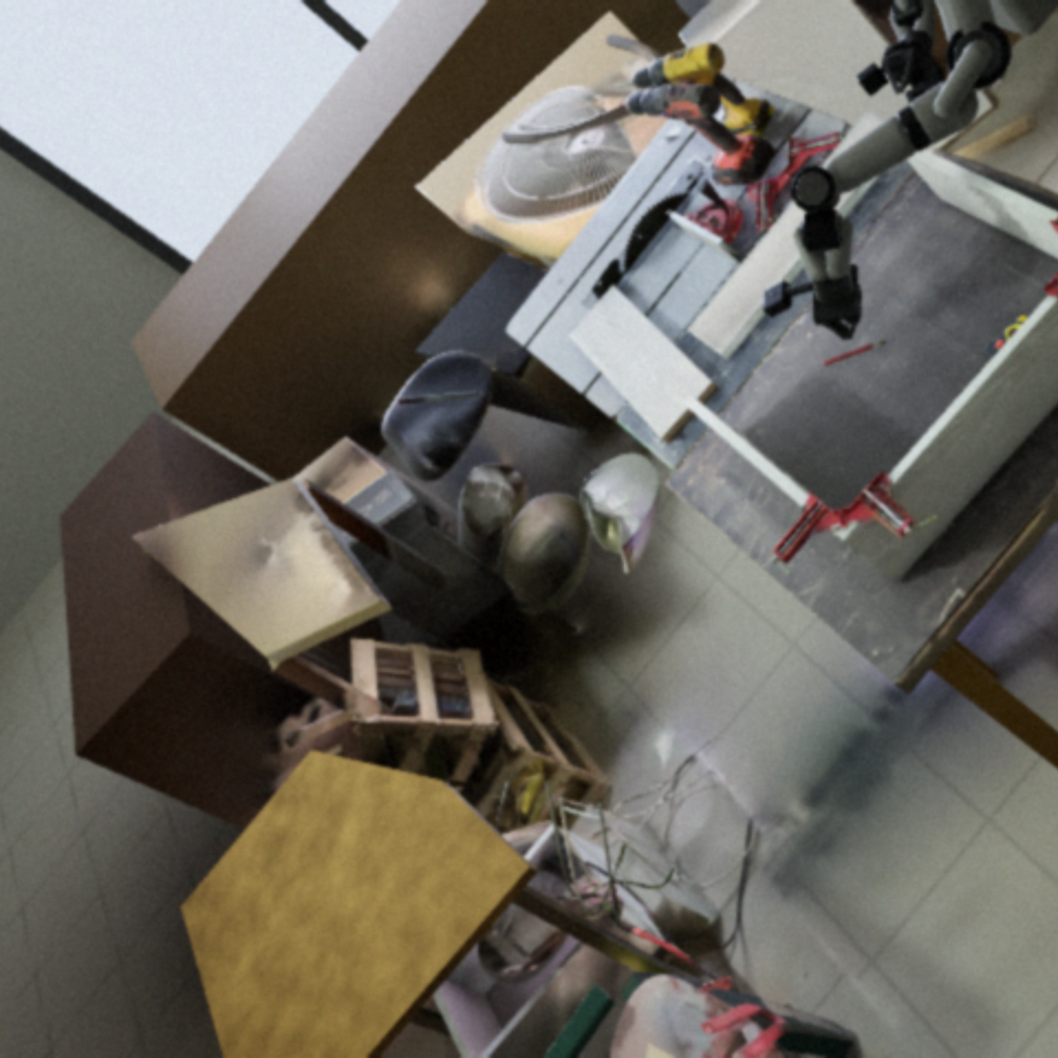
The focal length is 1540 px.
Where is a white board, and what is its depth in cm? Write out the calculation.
Position in the image: (662, 380)
Endpoints: (617, 389), (667, 337)
Size in pixels = sqrt((667 - 617)^2 + (389 - 337)^2) = 72 px
Real size: about 13.0 cm
Depth = focal length * real size / size in pixels = 1540 * 13.0 / 72 = 278.1 cm
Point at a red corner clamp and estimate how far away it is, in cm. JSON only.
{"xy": [869, 508], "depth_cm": 205.6}
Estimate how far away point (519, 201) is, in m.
3.926
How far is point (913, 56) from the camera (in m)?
2.606
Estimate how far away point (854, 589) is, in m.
2.190
